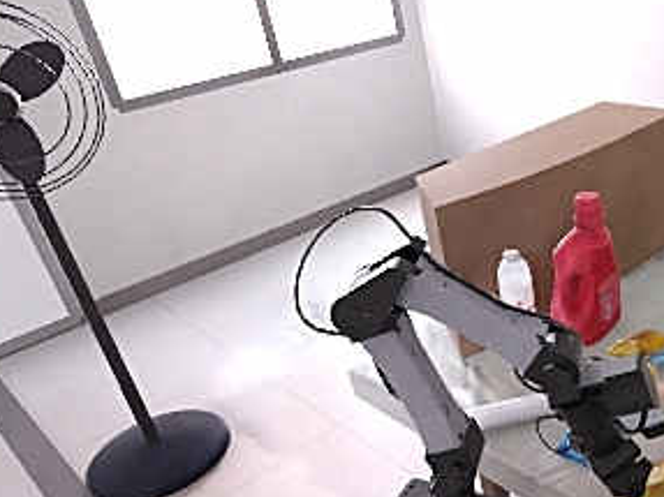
Is the distance from the camera to point [591, 461] smaller than the distance from the camera to point [632, 232]? Return a boolean.
true
Pick the farther one: point [554, 394] or point [359, 444].
Farther: point [359, 444]
Find the depth of point [385, 428].
I'd estimate 7.0 ft.
camera to point [510, 239] longer than camera to point [371, 451]? Return a boolean.
false
Measure point [371, 451] to point [632, 232], straight line.
Approximately 3.2 ft.
Any idea how far point [510, 239] is from point [554, 394]?
Looks like 1.9 ft.
